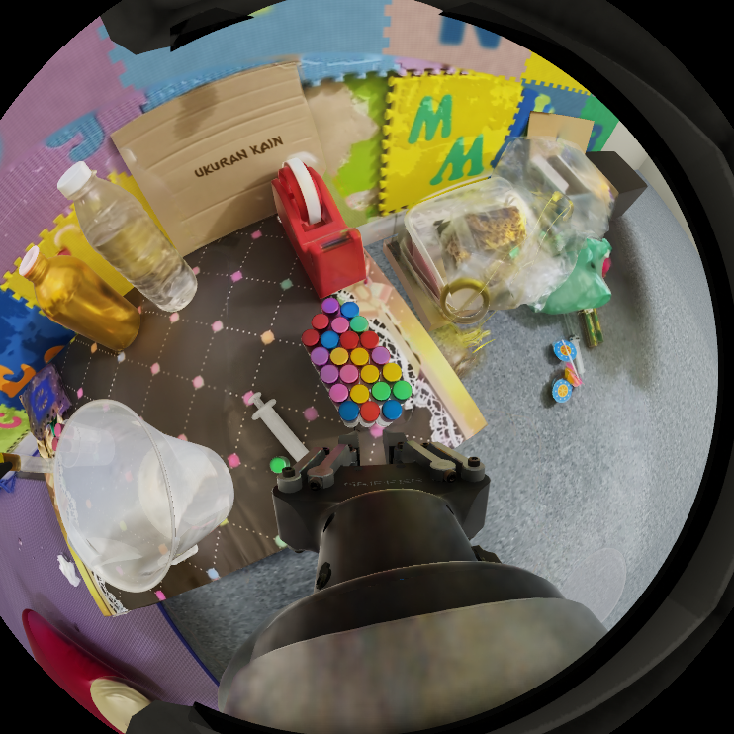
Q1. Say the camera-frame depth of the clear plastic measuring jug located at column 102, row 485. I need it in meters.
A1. Approximately 0.188 m

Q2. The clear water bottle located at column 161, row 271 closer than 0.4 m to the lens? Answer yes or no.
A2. Yes

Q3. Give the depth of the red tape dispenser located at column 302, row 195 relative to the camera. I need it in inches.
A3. Approximately 11.2 in

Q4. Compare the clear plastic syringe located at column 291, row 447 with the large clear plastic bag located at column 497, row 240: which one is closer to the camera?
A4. The clear plastic syringe

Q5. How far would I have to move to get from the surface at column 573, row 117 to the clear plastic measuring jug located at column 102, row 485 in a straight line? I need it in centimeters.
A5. Approximately 109.9 cm

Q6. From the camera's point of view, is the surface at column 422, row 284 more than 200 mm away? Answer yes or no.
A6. Yes

